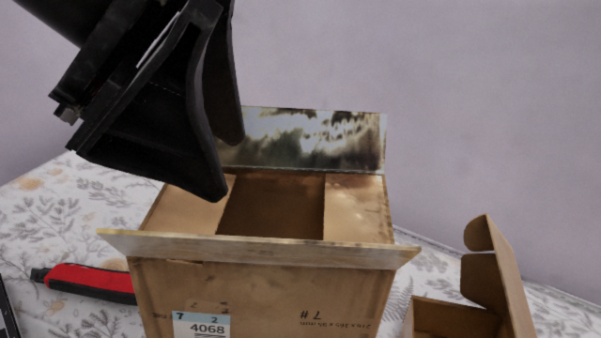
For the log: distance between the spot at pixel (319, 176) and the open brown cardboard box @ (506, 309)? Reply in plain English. I get 9.6 in.
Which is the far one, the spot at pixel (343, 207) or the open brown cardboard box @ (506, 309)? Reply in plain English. It's the open brown cardboard box @ (506, 309).
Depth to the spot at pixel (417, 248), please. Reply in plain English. That's 9.1 in.
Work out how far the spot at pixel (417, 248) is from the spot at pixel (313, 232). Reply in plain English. 6.5 in
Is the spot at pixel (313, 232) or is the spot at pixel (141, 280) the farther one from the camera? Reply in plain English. Farther: the spot at pixel (313, 232)
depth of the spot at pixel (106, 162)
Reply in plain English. It's roughly 8.8 in from the lens.
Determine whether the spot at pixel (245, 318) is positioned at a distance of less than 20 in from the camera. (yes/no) Yes.
